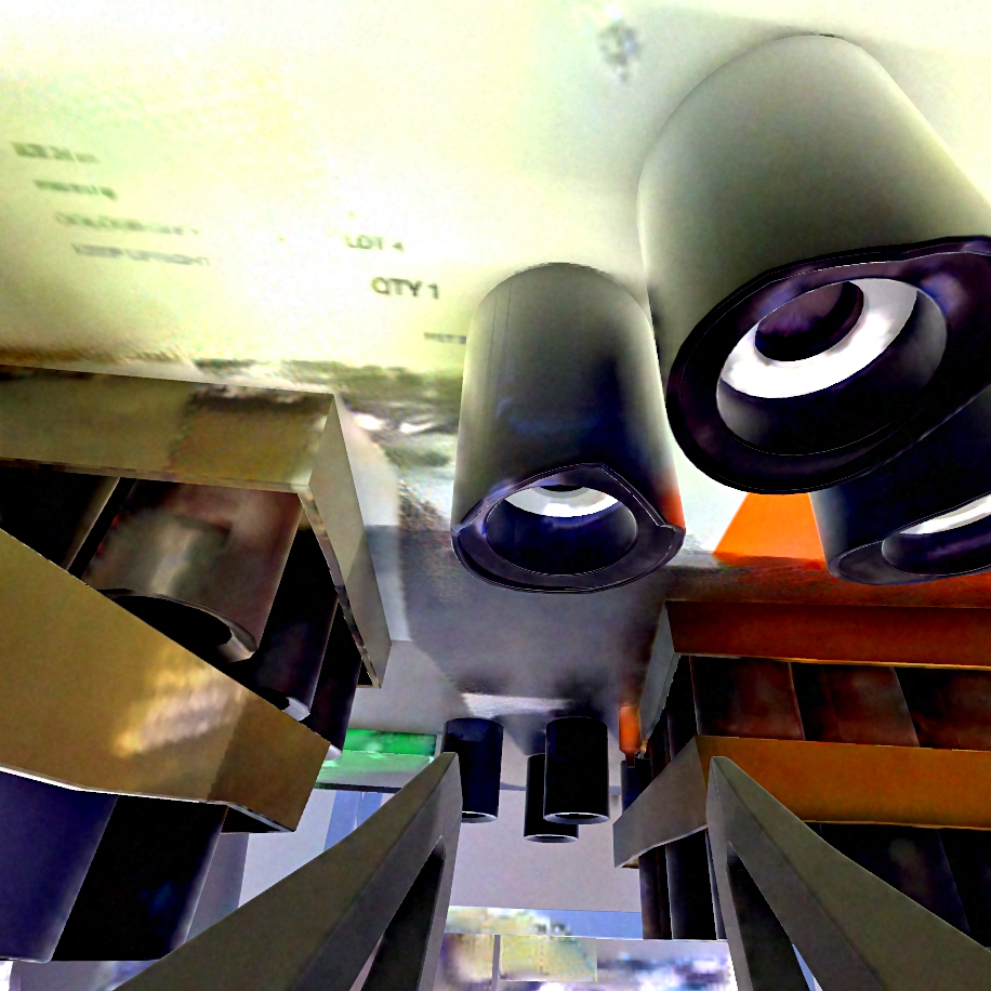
Out of the cardboard tray at column 293, row 440 and the brown box at column 71, row 721, closest to the camera is the brown box.
Based on the photo, the length of the dark hollow cylinder at column 583, row 400 is estimated at 6 inches.
The dark hollow cylinder at column 583, row 400 has a width of 3 inches.
